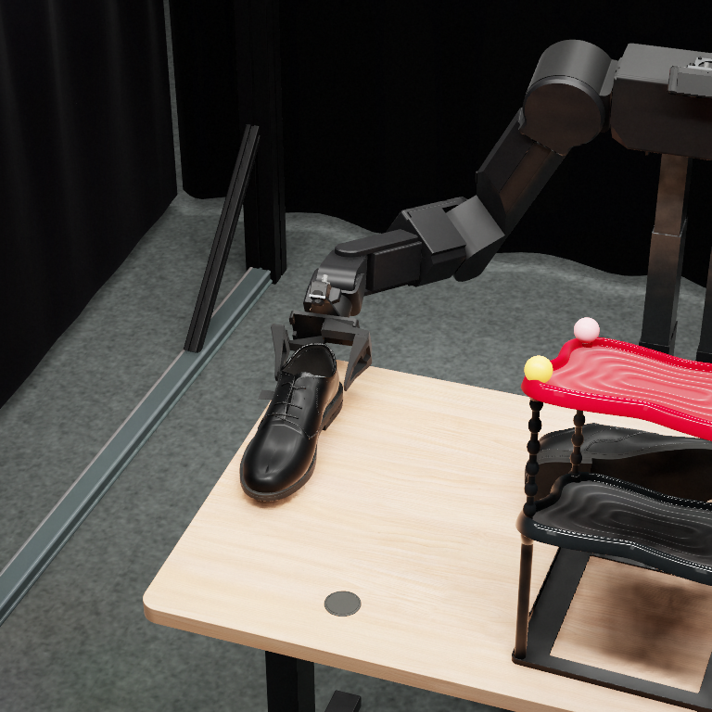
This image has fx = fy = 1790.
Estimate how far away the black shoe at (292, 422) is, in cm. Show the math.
Real size: about 8.2 cm
Opposite edges: (266, 411), (319, 434)
Size in the image = sqrt((319 - 266)^2 + (434 - 411)^2) = 58 px
Distance from the camera = focal length * real size / size in the image = 1790 * 8.2 / 58 = 253.1 cm
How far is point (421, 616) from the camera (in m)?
2.26
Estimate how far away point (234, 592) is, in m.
2.29
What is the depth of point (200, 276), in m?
4.23
